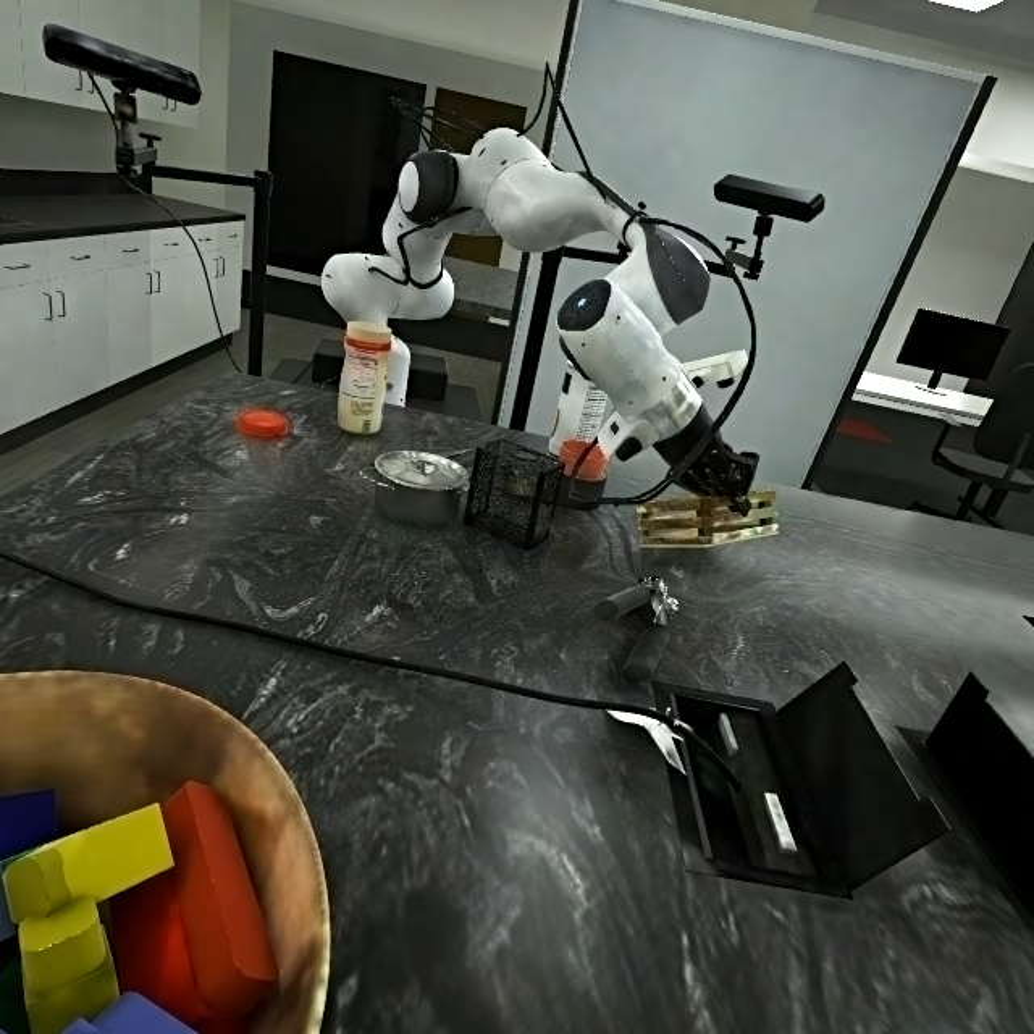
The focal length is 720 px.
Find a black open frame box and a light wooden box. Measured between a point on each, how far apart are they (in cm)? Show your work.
Black open frame box: pixel (495, 445), depth ≈ 94.7 cm
Light wooden box: pixel (701, 535), depth ≈ 88.6 cm
Gap in the image plane ≈ 28.3 cm
Depth gap = 94.7 − 88.6 = 6.1 cm
Total distance = √(gap in the image plane² + depth gap²) = √(28.3² + 6.1²) = 28.9 cm
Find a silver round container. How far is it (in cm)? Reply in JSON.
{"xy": [422, 512], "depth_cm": 91.3}
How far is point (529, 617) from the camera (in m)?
0.775
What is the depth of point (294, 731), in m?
0.559
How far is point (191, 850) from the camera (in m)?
0.364
